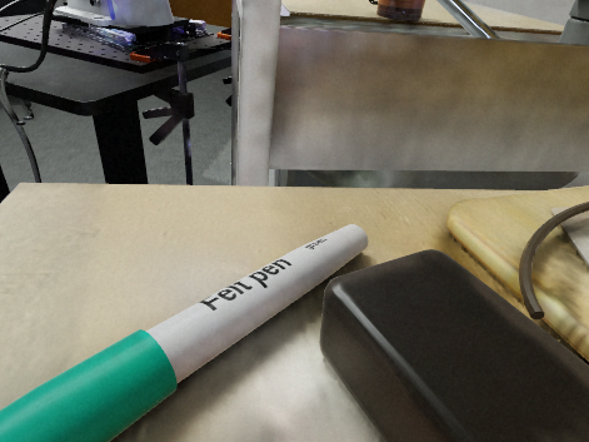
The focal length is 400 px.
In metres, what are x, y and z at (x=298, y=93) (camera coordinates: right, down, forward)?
(0.002, -0.079, 0.245)

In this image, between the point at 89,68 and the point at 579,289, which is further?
the point at 89,68

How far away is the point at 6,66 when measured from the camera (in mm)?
519

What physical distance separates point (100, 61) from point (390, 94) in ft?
1.832

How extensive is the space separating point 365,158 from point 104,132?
2.606 ft

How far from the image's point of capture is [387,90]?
0.827 feet

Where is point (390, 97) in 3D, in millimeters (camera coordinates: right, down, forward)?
(62, -80, 255)

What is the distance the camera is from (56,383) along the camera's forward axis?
3.26 inches

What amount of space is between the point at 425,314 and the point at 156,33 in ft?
2.639

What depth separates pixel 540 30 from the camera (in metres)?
0.807

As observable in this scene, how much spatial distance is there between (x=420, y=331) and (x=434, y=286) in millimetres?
17

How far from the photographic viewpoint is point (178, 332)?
9.8cm

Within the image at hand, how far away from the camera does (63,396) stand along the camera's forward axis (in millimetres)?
81

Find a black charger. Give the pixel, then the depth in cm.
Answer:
(550, 426), 7.6 cm

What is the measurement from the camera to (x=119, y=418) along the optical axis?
0.085m

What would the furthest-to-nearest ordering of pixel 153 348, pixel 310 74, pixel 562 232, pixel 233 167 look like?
pixel 233 167 → pixel 310 74 → pixel 562 232 → pixel 153 348

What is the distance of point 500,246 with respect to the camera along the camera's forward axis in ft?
0.493

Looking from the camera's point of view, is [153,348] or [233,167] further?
[233,167]
